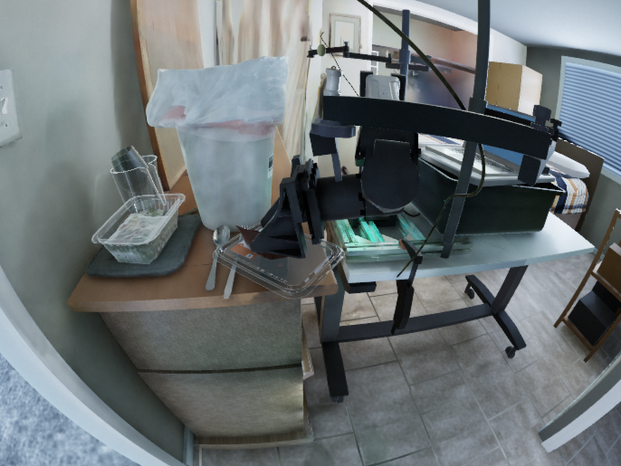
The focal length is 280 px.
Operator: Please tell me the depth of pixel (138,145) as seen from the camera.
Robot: 735 millimetres
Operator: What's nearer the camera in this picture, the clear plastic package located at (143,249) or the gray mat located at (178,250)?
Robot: the clear plastic package
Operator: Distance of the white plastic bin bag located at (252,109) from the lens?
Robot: 414 millimetres
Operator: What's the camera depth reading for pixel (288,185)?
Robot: 288 millimetres
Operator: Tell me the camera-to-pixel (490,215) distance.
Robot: 743 millimetres
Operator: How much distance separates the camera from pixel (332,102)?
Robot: 213 millimetres
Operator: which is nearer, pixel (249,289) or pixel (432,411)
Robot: pixel (249,289)
